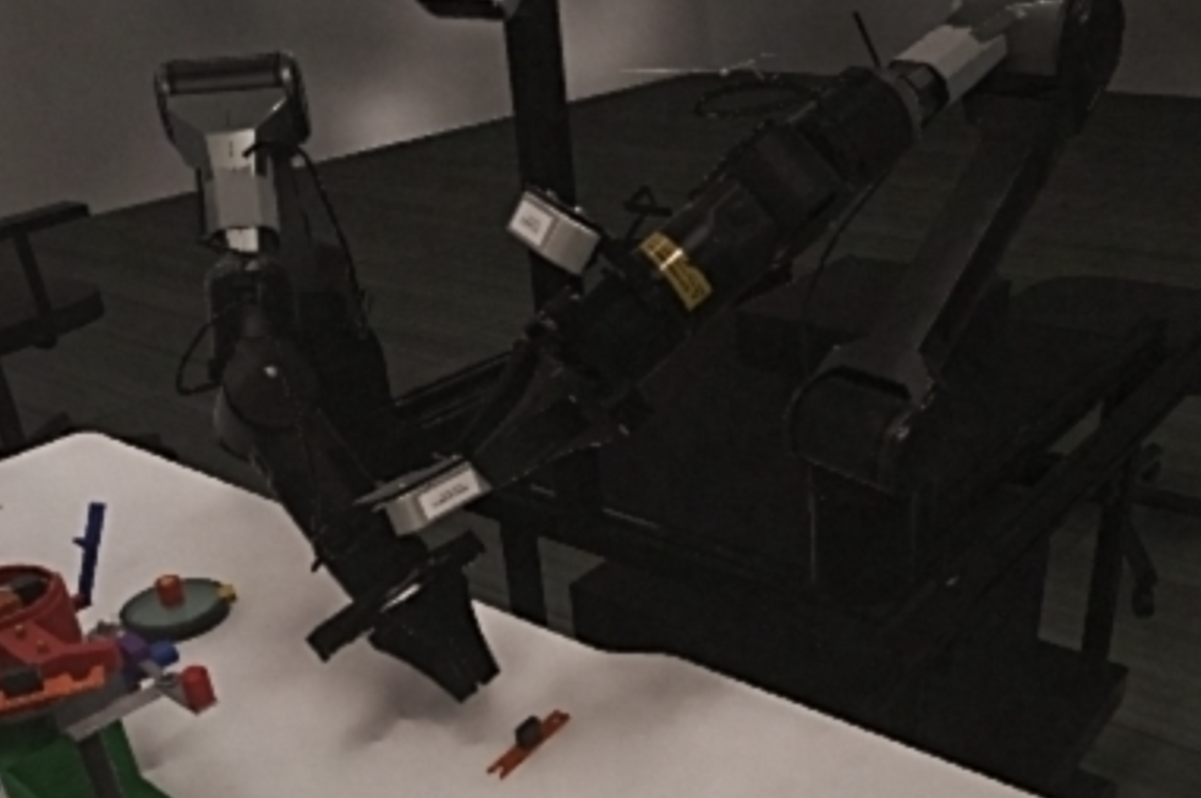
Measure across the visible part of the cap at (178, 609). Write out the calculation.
Real span ≈ 8.5 cm
Opposite edges: (122, 609), (232, 609)
Span in pixels = 232 − 122 = 110 px
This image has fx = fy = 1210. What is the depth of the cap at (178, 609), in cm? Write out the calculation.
Depth = focal length × real span ÷ span in pixels = 1210 × 8.5 ÷ 110 = 93.5 cm
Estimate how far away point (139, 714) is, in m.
0.849
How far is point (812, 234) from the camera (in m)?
0.662
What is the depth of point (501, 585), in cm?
246.5
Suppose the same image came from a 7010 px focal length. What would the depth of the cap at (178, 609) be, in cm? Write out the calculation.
Depth = focal length × real span ÷ span in pixels = 7010 × 8.5 ÷ 110 = 541.7 cm
